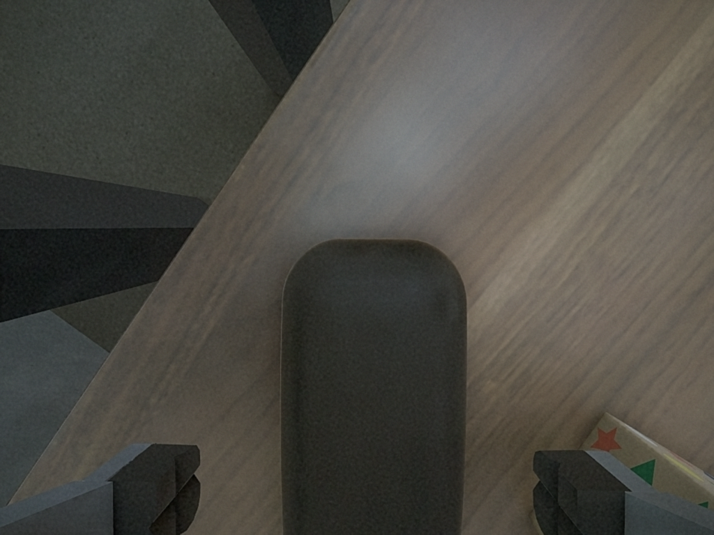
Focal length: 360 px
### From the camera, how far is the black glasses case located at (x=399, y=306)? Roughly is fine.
11 centimetres

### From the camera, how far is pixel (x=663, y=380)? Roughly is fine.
15 centimetres

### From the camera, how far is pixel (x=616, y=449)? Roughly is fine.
13 centimetres

